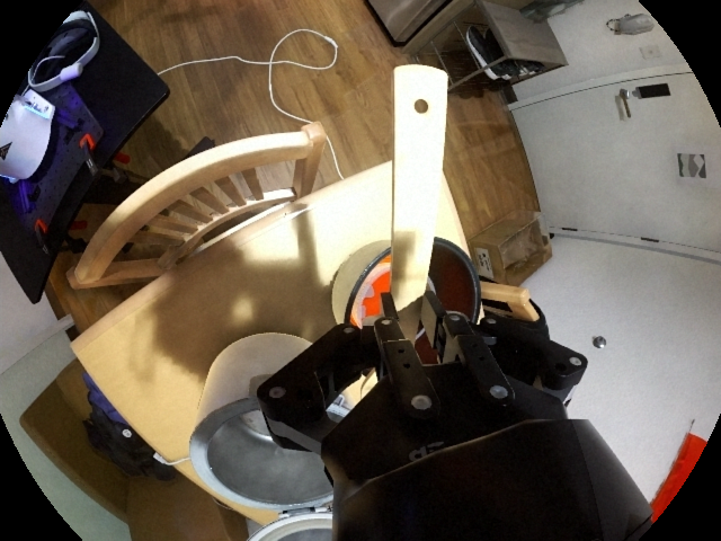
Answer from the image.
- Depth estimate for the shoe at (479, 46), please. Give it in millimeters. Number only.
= 825
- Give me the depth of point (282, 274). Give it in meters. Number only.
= 0.445
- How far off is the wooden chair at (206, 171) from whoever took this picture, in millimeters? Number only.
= 299
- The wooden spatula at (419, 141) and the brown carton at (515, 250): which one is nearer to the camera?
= wooden spatula
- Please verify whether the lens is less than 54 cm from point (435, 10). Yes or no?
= No
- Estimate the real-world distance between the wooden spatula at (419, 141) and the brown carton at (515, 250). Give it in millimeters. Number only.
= 1569
